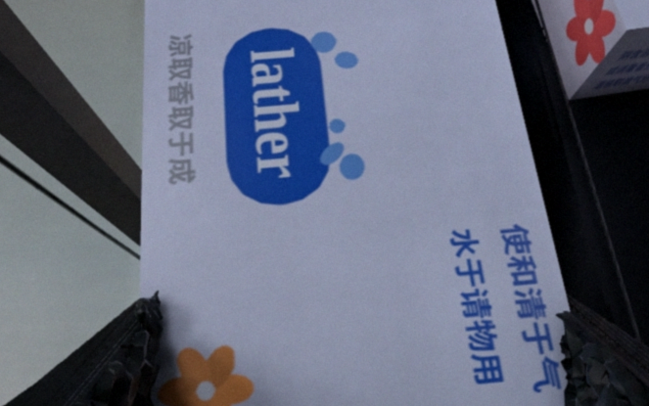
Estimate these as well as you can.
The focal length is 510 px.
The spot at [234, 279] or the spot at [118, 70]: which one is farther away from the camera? the spot at [118, 70]
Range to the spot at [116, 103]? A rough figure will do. about 1.45 m
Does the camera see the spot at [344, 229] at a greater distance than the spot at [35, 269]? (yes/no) no
